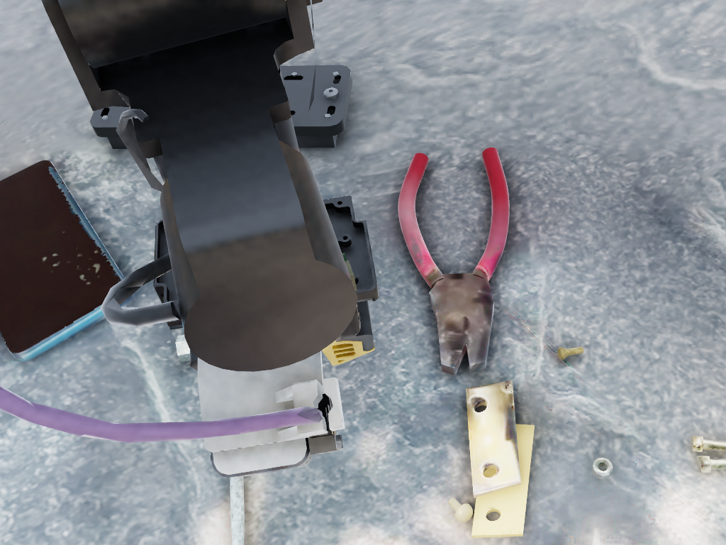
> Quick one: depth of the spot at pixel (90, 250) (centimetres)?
roughly 59.3 cm
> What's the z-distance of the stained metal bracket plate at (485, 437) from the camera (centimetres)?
roughly 47.7 cm
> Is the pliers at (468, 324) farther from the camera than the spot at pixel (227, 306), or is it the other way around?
the pliers at (468, 324)
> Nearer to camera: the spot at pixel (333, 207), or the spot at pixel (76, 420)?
the spot at pixel (76, 420)
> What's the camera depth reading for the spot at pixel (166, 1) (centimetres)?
roughly 25.6 cm
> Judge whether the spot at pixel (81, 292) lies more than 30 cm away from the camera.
yep
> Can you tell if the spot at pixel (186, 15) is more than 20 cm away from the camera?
yep
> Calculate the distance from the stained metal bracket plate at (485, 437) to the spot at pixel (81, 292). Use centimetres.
roughly 28.7 cm
